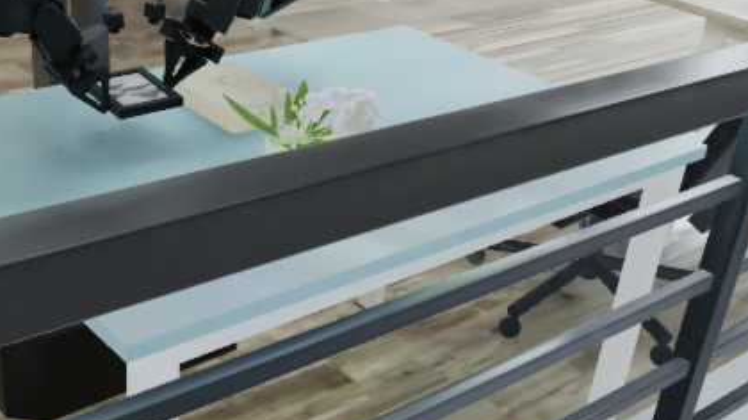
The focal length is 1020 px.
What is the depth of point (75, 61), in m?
1.518
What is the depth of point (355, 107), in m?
1.469
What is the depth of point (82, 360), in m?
2.092
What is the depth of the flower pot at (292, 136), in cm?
152.6
